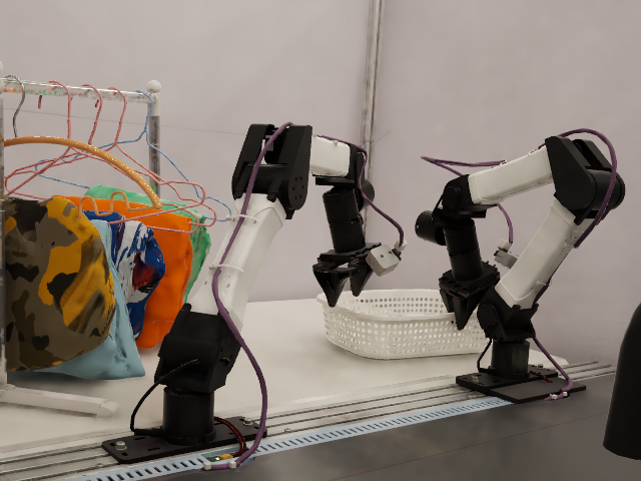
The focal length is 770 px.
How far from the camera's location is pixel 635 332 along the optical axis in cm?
45.3

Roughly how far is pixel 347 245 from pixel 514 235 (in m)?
0.54

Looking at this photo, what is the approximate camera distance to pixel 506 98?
170.9 centimetres

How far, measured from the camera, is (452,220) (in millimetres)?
1391

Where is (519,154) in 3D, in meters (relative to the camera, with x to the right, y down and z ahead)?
(0.436, -0.188, 1.682)

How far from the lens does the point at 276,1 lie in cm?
186.4

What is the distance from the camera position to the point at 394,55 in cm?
200.2

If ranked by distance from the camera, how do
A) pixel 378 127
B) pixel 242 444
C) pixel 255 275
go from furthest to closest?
pixel 378 127, pixel 255 275, pixel 242 444

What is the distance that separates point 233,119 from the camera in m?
1.83

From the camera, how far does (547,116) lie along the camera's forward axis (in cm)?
162.2

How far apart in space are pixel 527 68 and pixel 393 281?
25.47 inches

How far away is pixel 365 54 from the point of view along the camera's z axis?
2044mm

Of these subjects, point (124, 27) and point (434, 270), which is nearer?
point (124, 27)

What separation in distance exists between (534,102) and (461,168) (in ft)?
0.81

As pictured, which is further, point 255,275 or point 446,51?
point 446,51

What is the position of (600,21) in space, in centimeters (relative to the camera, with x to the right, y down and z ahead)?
(55.5, -43.4, 152.0)

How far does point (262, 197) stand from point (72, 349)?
34.2 cm
